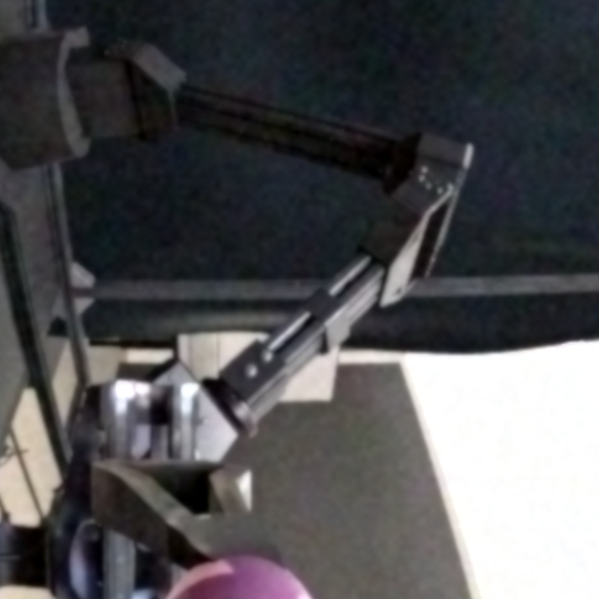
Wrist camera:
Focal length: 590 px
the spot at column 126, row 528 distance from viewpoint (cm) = 16
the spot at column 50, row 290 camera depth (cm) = 75
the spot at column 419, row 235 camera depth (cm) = 39
